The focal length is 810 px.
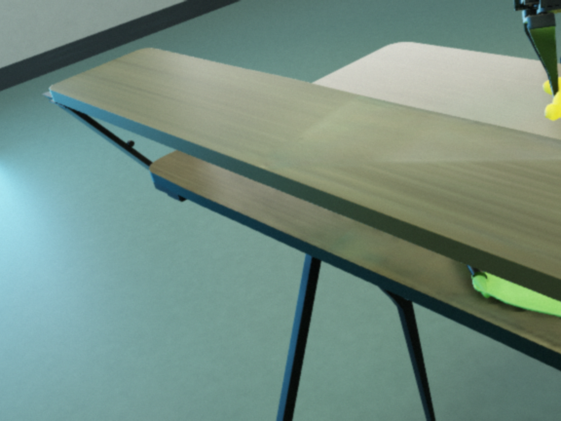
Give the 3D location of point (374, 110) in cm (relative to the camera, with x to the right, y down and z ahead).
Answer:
(7.1, -7.5, 61.0)

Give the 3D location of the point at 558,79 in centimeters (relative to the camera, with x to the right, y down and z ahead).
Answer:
(25.4, -11.9, 73.6)

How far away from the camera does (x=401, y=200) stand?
0.483 metres

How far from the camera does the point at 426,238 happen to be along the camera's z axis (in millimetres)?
452

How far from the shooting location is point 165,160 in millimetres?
930

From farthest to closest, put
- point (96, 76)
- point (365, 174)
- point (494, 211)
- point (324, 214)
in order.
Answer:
point (96, 76) > point (324, 214) > point (365, 174) > point (494, 211)

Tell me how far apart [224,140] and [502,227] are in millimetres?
251

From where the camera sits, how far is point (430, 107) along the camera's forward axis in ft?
2.982

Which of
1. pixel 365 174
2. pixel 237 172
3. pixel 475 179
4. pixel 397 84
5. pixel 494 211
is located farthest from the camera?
pixel 397 84

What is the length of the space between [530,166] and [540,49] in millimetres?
227

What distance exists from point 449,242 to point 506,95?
0.507m

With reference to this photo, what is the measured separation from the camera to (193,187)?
0.852 meters

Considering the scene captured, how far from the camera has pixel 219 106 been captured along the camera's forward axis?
683 mm

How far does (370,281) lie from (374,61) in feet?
1.618

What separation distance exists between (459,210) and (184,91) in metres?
0.352

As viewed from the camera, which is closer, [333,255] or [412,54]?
[333,255]

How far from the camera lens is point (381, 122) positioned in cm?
58.8

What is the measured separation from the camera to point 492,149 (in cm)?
51.6

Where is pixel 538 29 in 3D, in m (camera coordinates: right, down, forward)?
(0.205, -0.144, 0.641)

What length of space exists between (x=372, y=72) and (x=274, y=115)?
1.418 ft

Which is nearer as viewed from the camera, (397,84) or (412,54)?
(397,84)

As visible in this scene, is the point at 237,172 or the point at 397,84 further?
the point at 397,84

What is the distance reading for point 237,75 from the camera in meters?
0.745
